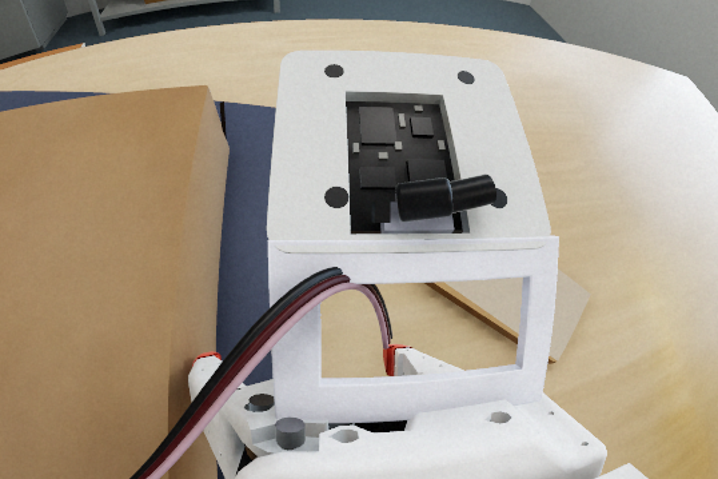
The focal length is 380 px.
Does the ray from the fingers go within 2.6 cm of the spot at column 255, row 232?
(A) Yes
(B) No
B
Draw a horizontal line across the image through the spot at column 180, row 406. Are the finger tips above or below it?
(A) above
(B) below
A
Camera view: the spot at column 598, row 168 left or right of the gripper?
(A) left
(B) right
B
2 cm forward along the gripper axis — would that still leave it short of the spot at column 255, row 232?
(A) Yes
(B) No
A
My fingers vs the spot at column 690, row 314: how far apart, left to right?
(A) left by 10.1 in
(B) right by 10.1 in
B
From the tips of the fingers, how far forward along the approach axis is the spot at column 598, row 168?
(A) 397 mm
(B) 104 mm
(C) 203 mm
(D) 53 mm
B
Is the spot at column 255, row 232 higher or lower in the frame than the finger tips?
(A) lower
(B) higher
B
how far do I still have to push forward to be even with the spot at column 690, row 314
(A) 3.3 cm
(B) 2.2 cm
A
